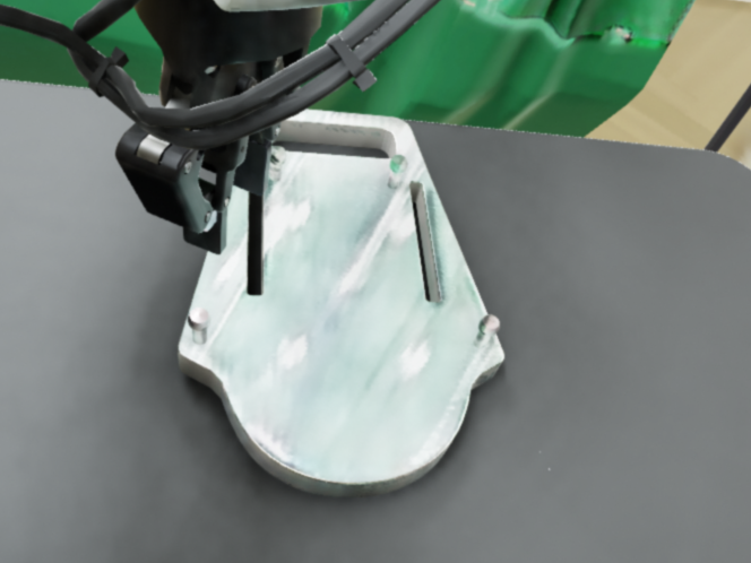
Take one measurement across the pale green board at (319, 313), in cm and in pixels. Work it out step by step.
Real size ≈ 18.9 cm
Opposite edges: (185, 375), (461, 249)
Size in the image = √((461 - 185)² + (375 - 249)²) = 303 px
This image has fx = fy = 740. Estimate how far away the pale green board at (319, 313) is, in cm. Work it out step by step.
Distance = focal length × real size / size in the image = 740 × 18.9 / 303 = 46.2 cm
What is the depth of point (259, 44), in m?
0.275
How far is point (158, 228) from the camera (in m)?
0.469
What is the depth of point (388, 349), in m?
0.426
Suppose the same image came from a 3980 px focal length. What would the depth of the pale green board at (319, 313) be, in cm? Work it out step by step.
Distance = focal length × real size / size in the image = 3980 × 18.9 / 303 = 248.3 cm
